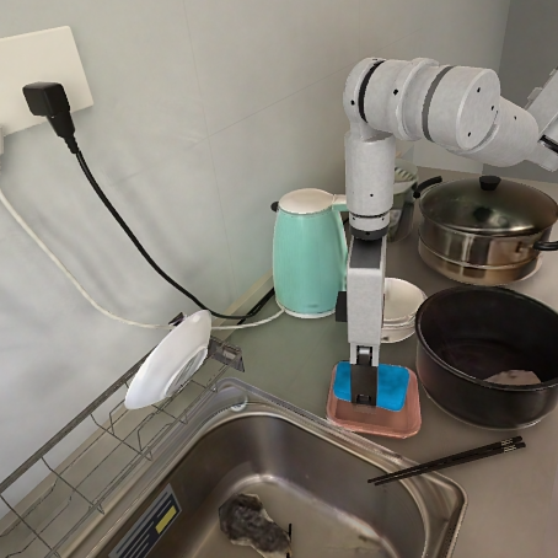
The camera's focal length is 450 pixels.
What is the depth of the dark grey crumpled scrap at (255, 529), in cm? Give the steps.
Actual size ≈ 7.0 cm
Edges: (238, 544), (270, 518)
Size in pixels = √((270 - 238)² + (544 - 518)²) = 41 px
Distance = focal length · actual size / size in pixels = 450 · 7.0 / 41 = 76.8 cm
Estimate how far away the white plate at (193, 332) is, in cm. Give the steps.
Actual size ≈ 16.9 cm
Edges: (126, 408), (211, 323)
Size in pixels = √((211 - 126)² + (408 - 323)²) = 120 px
Distance = focal length · actual size / size in pixels = 450 · 16.9 / 120 = 63.4 cm
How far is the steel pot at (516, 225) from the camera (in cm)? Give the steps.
Actual size ≈ 23.2 cm
Edges: (495, 176), (495, 284)
Size in pixels = 284 - 176 = 108 px
Distance = focal length · actual size / size in pixels = 450 · 23.2 / 108 = 96.7 cm
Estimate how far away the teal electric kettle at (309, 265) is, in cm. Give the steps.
Actual size ≈ 25.3 cm
Edges: (309, 188), (309, 313)
Size in pixels = 313 - 188 = 125 px
Distance = focal length · actual size / size in pixels = 450 · 25.3 / 125 = 91.1 cm
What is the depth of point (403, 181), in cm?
105.4
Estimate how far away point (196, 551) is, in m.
0.78
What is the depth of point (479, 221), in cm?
91.0
